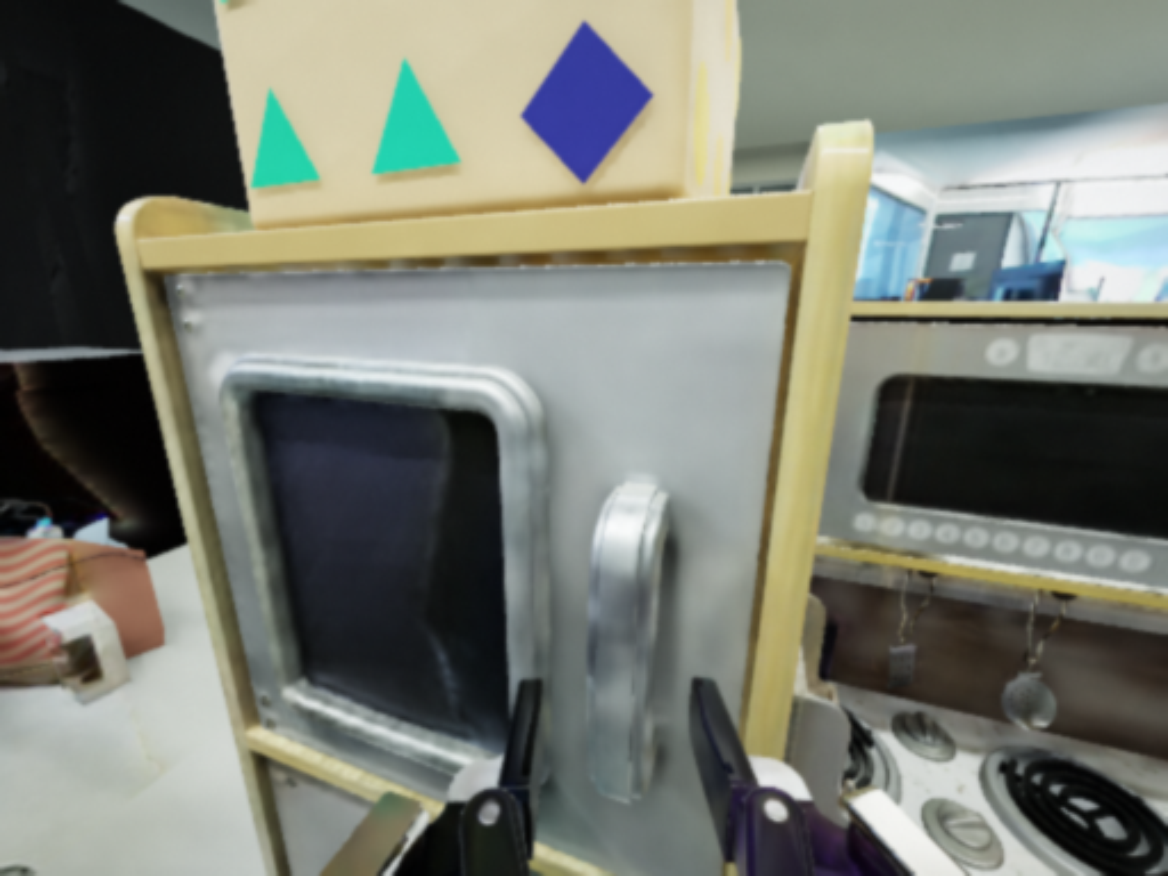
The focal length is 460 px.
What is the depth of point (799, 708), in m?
0.161
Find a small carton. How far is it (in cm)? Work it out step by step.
Location: (90, 646)
Endpoints: (71, 607), (101, 695)
Size in the image = sqrt((101 - 71)^2 + (695 - 607)^2) = 93 px
Actual size: about 24.9 cm
Distance = focal length * actual size / size in the image = 460 * 24.9 / 93 = 123.2 cm
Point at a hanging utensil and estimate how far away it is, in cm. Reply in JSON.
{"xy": [1029, 722], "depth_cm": 41.9}
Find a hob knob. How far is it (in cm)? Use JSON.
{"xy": [972, 838], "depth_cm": 36.9}
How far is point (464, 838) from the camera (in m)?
0.091
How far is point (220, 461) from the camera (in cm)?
21.4
